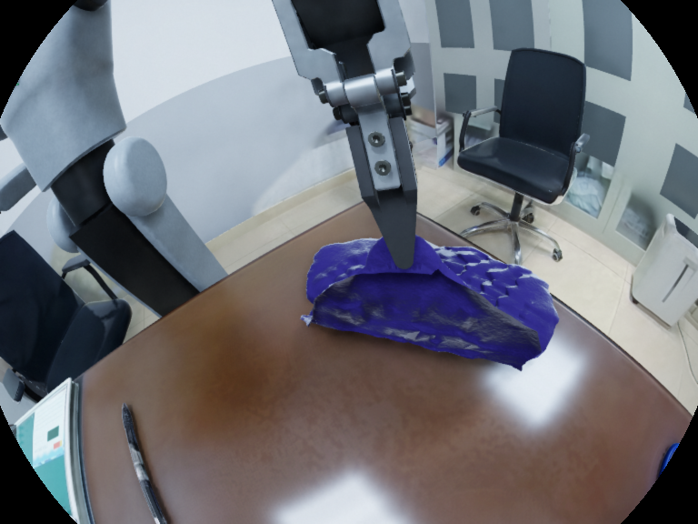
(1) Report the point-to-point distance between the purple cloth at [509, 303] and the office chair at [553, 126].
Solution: 1297 mm
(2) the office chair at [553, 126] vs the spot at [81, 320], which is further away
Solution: the office chair at [553, 126]
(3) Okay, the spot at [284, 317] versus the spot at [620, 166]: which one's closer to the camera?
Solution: the spot at [284, 317]
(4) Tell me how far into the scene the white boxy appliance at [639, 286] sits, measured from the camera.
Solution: 724 mm
